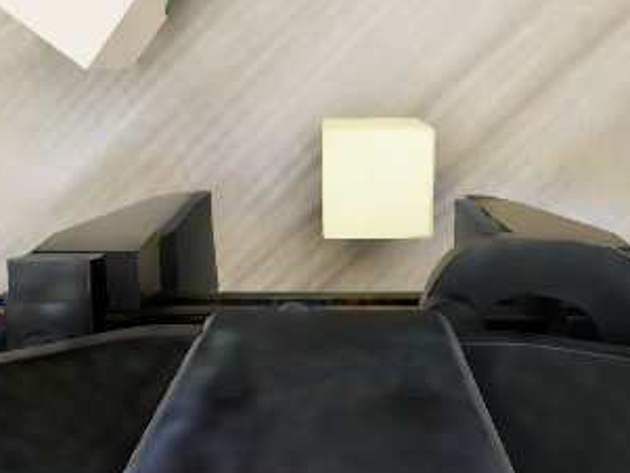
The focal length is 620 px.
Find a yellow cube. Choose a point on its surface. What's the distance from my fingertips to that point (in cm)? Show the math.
Where the fingertips would meet: at (334, 250), depth ~ 13.3 cm
Yellow cube: at (363, 185), depth ~ 15.9 cm
Forward = object depth - fingertip depth = 15.9 - 13.3 = 2.6 cm
Right of the fingertips ~ 0.7 cm
Down from the fingertips ~ -1.3 cm
Straight-line distance = sqrt(forward**2 + right**2 + down**2) = sqrt(2.6**2 + 0.7**2 + (-1.3)**2) = 3.0 cm
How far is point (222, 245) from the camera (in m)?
0.19
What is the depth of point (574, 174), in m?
0.19
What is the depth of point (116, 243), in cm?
8.9
